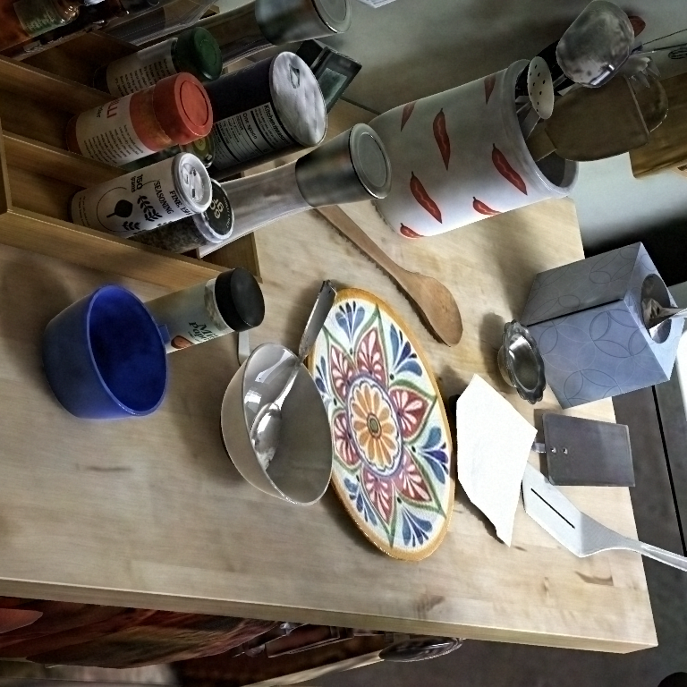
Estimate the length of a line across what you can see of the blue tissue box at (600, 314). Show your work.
Physical size ≈ 15.7 cm
Opposite edges: (583, 259), (624, 392)
Size in the image = sqrt((624 - 583)^2 + (392 - 259)^2) = 139 px
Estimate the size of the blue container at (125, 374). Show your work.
Physical size ≈ 10.6 cm
Opposite edges: (106, 285), (106, 419)
Size in the image = 419 - 285 = 134 px
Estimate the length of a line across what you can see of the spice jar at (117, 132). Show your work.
Physical size ≈ 5.2 cm
Opposite edges: (106, 102), (128, 162)
Size in the image = sqrt((128 - 106)^2 + (162 - 102)^2) = 64 px
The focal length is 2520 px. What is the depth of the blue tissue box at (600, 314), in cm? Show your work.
Depth = focal length * physical size / size in the image = 2520 * 15.7 / 139 = 284.6 cm
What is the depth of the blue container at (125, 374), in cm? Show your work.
Depth = focal length * physical size / size in the image = 2520 * 10.6 / 134 = 199.3 cm
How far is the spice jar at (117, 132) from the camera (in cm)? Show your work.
Depth = focal length * physical size / size in the image = 2520 * 5.2 / 64 = 204.8 cm
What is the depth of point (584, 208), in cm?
304.8
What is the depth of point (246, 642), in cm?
262.5
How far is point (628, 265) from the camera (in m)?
2.734
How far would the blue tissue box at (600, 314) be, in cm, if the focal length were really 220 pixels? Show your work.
Depth = focal length * physical size / size in the image = 220 * 15.7 / 139 = 24.8 cm
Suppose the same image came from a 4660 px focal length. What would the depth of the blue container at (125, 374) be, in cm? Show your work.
Depth = focal length * physical size / size in the image = 4660 * 10.6 / 134 = 368.6 cm
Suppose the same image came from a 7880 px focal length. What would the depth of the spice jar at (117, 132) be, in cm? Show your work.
Depth = focal length * physical size / size in the image = 7880 * 5.2 / 64 = 640.2 cm
